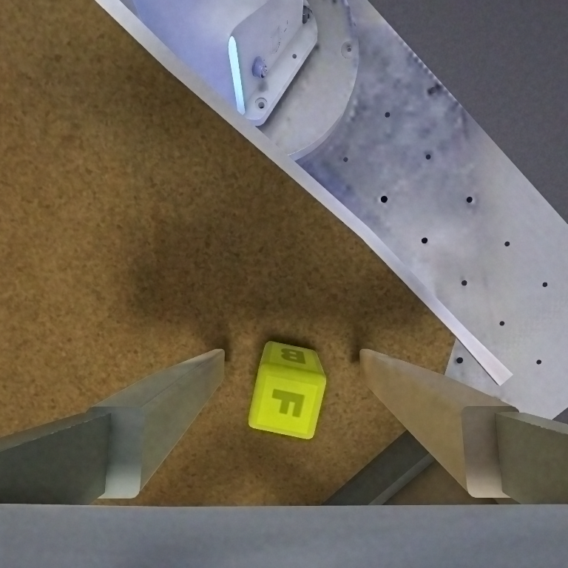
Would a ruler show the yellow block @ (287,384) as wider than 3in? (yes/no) no
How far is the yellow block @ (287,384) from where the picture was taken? about 3.5in
